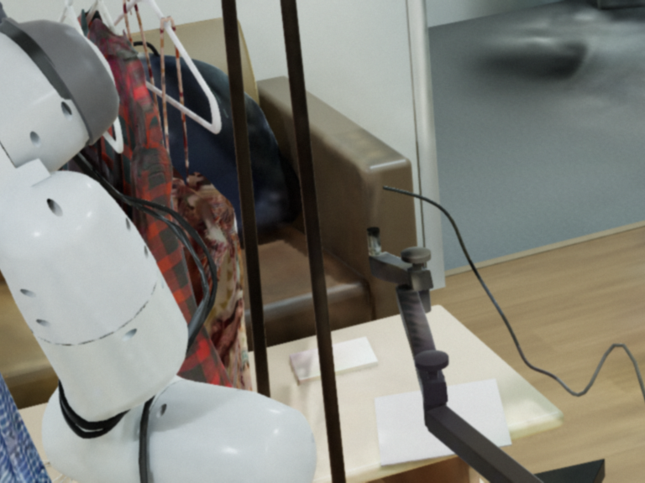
**Question:** Looking at this photo, what's the depth of the point at (x=259, y=205) in m? Roughly is fine.
**Answer:** The point at (x=259, y=205) sits about 3.5 meters away.

**Question:** Camera-to-white rectangular block at (x=346, y=352) range in m? Roughly is fine.
**Answer:** 3.0 meters from the camera.

**Question:** how far behind the point at (x=107, y=315), depth-wise, is the clothes rack at (x=310, y=214) in m? Roughly is fine.
**Answer:** Roughly 0.8 meters.

**Question:** Tell me how far into the scene the point at (x=470, y=411) sits, measured from the camera. In m, please. Roughly is fine.
**Answer:** It's 2.8 meters away.

**Question:** From this vantage point, how far off is the point at (x=257, y=119) in m? Roughly is fine.
**Answer:** The point at (x=257, y=119) sits about 3.6 meters away.

**Question:** Is the point at (x=134, y=422) out past 0.7 meters from the camera? Answer yes or no.
**Answer:** yes

**Question:** Is the point at (x=159, y=30) in excess of 1.7 meters from the lens? Answer yes or no.
**Answer:** yes

